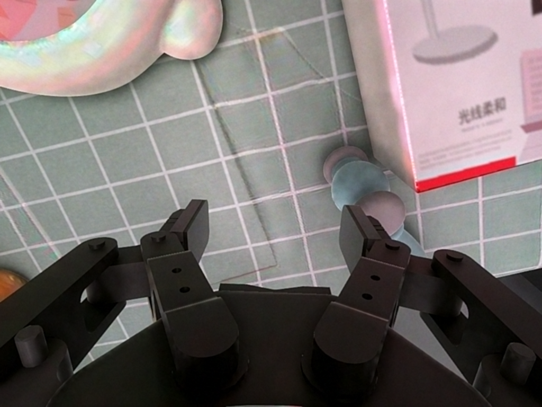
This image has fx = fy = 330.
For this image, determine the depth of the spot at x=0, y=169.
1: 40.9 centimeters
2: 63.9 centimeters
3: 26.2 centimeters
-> 3
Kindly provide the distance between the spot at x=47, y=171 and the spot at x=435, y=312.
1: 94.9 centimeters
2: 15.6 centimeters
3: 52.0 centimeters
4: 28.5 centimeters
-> 4
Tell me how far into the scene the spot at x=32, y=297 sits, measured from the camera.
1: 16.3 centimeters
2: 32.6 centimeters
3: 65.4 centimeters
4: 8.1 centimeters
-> 4
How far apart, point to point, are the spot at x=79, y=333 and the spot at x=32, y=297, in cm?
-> 1.7 centimeters
